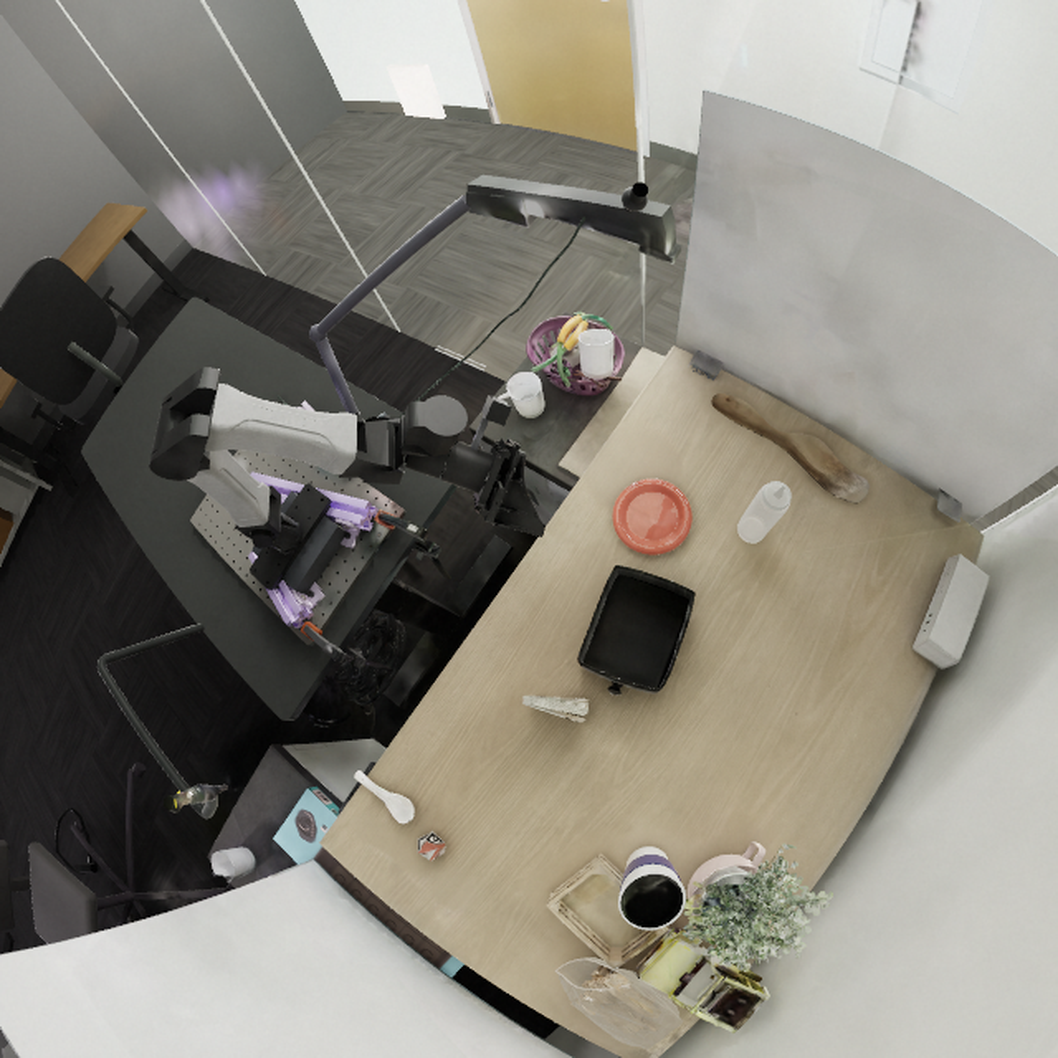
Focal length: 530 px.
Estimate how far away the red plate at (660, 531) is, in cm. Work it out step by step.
True span ≈ 13.4 cm
Edge pixels: (624, 489), (679, 544)
Span in pixels = √((679 - 624)² + (544 - 489)²) = 78 px
Distance from the camera = focal length × true span / span in pixels = 530 × 13.4 / 78 = 91.1 cm
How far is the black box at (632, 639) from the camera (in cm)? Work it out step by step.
True span ≈ 19.4 cm
Edge pixels: (613, 694), (656, 575)
Span in pixels = √((656 - 613)² + (694 - 575)²) = 127 px
Distance from the camera = focal length × true span / span in pixels = 530 × 19.4 / 127 = 81.0 cm
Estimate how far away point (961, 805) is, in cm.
46.9
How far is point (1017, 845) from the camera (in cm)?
32.4
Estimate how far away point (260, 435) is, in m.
0.533
